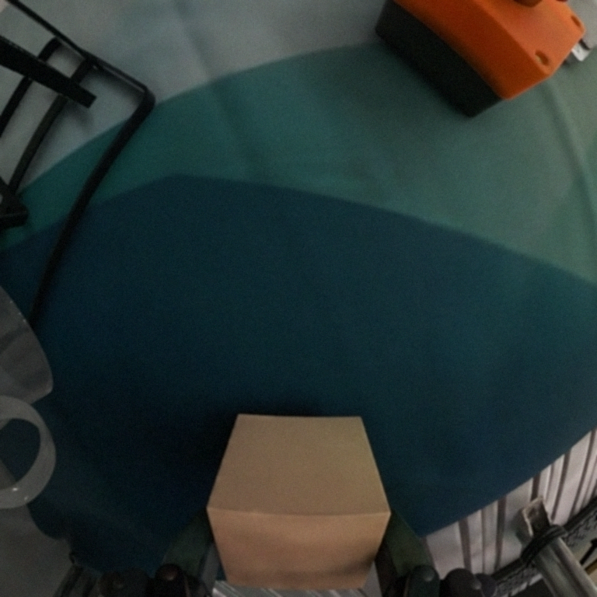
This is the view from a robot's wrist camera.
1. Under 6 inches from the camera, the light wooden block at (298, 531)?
yes
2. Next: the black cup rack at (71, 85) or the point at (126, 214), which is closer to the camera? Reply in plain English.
Between the point at (126, 214) and the black cup rack at (71, 85), the nearer to the camera turns out to be the black cup rack at (71, 85).
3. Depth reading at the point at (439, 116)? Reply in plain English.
The point at (439, 116) is at a depth of 5.0 inches.
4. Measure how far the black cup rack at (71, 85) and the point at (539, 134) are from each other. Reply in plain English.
distance from the black cup rack at (71, 85) to the point at (539, 134) is roughly 10.0 inches
